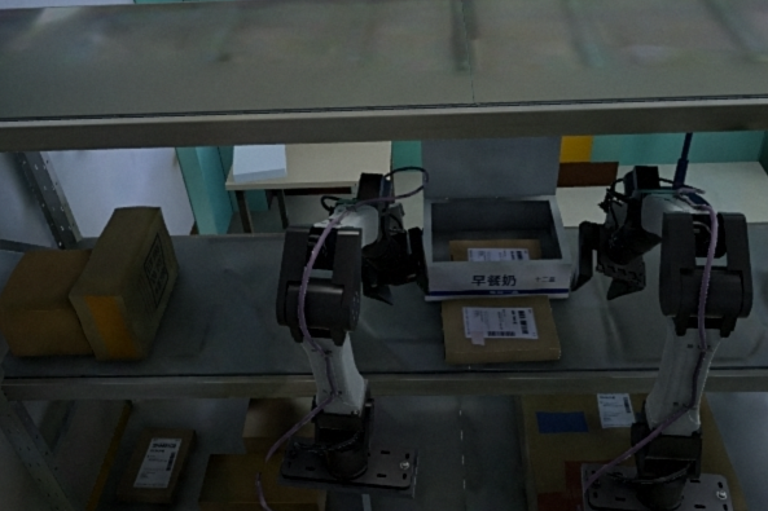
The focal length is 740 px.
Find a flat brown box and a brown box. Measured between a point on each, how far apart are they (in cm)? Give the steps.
Flat brown box: pixel (162, 478), depth ≈ 172.8 cm
Brown box: pixel (143, 267), depth ≈ 133.9 cm
Offset in the image plane ≈ 53.5 cm
Depth offset = 172.8 - 133.9 = 38.9 cm
Straight-line distance = √(offset in the image plane² + depth offset²) = √(53.5² + 38.9²) = 66.1 cm
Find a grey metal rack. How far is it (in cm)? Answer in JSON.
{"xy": [363, 52], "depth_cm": 109.2}
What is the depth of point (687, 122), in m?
0.951
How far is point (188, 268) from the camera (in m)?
1.532
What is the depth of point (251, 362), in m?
1.323
